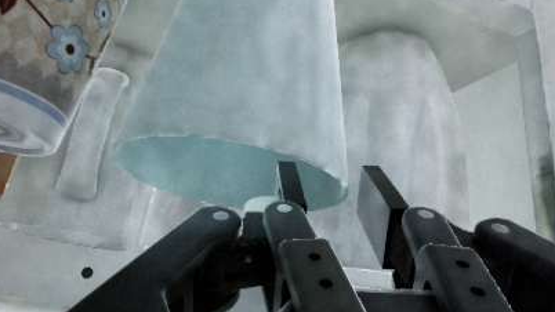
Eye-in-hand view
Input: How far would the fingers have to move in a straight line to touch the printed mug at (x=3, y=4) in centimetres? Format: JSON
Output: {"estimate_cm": 17.2}
